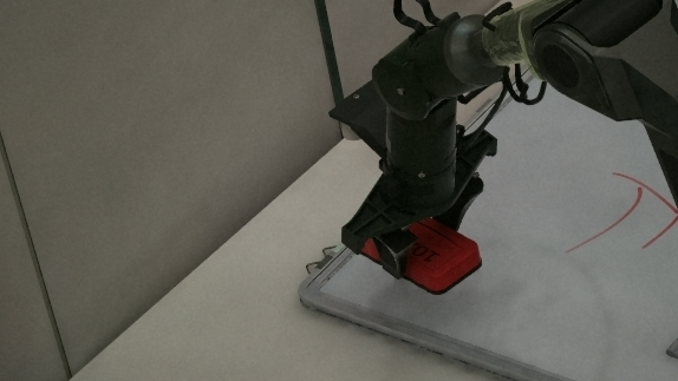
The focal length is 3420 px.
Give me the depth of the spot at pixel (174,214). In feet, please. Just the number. 10.1
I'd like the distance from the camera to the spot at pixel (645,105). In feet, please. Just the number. 8.2
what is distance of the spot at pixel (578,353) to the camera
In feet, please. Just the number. 9.5
